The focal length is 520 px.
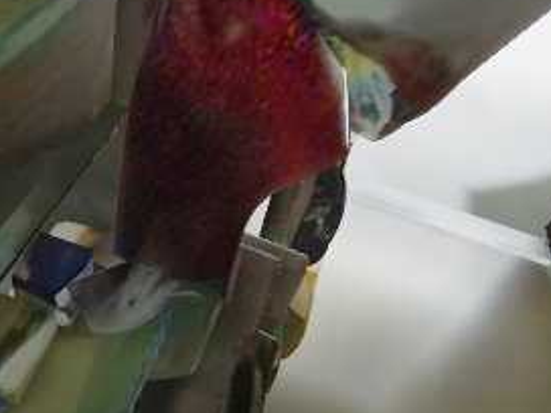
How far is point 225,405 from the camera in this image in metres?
0.419

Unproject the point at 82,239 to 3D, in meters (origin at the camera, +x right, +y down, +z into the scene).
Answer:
(-0.179, 0.031, 0.460)

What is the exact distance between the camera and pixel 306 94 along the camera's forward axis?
13.50 inches

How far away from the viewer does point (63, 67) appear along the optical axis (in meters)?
0.270

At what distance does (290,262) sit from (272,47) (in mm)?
224

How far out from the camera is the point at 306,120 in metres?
0.351

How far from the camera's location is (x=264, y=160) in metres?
0.341

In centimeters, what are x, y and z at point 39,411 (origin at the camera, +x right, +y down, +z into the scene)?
(-15.9, 13.6, 34.3)

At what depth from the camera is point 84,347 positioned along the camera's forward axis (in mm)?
379

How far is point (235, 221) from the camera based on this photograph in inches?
14.60

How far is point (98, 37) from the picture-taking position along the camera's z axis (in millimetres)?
300

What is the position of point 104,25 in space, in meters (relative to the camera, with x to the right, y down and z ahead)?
(-0.108, -0.115, 0.302)

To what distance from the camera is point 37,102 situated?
0.255 metres
